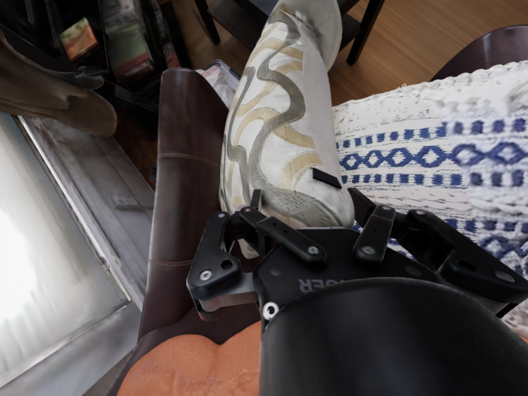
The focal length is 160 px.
Prompt: What distance along the pointing axis separates the jaws from the spot at column 486, row 209? Use centimetres.
Response: 5.8 centimetres

Prompt: From the hand camera, give the spot at column 206, row 218's vertical offset from the gripper centerline. Use centimetres.
Response: down by 17.5 centimetres

Prompt: Test item: indicate whether the spot at column 486, row 209 is located left or right of the gripper.
Response: right

Prompt: Advance the TCP 10 centimetres along its approach direction: would it remain short of the spot at column 267, row 24? Write 1 for yes and 0 for no.
Response: 1

Prompt: Is the gripper currently to the right of the spot at column 267, row 24, so that it must move left? Write 1 for yes and 0 for no.
Response: 1

